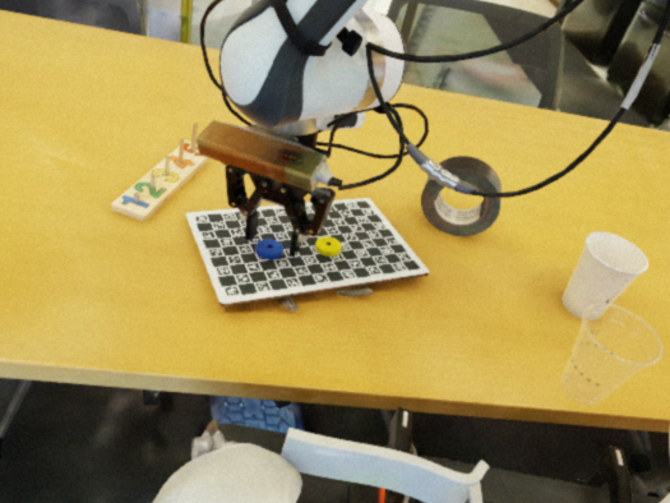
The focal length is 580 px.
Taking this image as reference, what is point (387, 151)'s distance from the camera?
3.665 feet

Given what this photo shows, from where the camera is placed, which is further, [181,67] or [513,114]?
[513,114]

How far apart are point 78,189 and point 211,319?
0.312 m

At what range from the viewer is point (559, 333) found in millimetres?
812

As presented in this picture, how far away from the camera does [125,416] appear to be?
168.3 centimetres

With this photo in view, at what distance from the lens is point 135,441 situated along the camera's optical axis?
1633mm

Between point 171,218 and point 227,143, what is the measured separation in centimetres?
26.4

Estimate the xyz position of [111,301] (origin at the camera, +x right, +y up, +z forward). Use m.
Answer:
(-0.266, -0.060, 0.695)

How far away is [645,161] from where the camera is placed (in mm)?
1329

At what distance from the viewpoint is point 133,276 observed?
734mm

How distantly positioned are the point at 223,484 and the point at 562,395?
49.8cm

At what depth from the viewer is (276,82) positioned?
0.475m

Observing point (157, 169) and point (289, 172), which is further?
point (157, 169)

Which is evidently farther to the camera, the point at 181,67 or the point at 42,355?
the point at 181,67

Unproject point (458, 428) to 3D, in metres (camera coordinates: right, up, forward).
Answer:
(0.404, -0.576, 1.884)

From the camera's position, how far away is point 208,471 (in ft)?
1.282

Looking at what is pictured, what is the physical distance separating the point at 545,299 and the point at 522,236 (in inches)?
6.01
